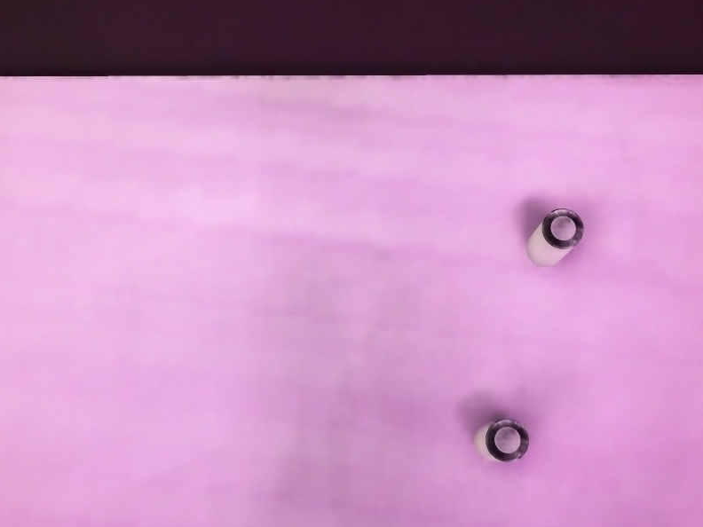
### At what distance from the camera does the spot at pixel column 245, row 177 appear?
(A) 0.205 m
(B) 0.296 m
A

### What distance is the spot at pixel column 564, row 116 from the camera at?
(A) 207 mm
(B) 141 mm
A

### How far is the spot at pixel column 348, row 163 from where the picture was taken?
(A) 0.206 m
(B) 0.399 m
A

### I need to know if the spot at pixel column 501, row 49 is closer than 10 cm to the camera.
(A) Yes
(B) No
B

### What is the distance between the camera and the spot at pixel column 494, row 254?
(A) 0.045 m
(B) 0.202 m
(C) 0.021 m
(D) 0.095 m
B

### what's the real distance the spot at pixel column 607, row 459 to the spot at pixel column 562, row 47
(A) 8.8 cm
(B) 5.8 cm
A

